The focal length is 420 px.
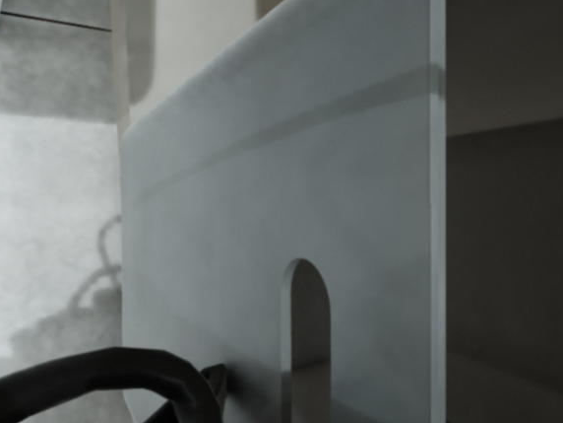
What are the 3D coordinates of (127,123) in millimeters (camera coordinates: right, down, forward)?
(-122, -71, 331)

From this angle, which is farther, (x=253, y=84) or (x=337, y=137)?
(x=253, y=84)

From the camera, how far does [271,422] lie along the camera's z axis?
0.389 feet

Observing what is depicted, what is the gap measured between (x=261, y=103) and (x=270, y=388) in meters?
0.080

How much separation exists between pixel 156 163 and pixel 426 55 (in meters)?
0.179

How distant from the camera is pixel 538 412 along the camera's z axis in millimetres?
332

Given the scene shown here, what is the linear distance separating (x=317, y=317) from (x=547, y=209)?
0.789ft

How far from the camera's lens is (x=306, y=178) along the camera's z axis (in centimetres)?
9.9

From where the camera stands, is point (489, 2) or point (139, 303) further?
point (139, 303)

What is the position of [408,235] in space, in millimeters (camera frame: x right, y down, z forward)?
(22, 4, 72)

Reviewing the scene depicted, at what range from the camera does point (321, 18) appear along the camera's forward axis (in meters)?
0.092

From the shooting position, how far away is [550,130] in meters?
0.370

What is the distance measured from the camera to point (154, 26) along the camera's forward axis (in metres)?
0.332

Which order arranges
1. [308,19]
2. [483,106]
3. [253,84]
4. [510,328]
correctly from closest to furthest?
[308,19], [253,84], [483,106], [510,328]

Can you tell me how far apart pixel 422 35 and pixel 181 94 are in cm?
13.9

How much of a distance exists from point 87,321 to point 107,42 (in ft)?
0.773

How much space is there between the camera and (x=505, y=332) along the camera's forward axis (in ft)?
1.378

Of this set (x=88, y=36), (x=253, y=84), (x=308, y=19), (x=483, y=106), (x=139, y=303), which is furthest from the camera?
(x=88, y=36)

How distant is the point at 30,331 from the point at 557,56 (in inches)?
15.47

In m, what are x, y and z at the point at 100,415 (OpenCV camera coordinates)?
(-0.153, 0.172, 0.364)

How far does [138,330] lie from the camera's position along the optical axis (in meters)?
0.273

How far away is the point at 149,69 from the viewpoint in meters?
0.331
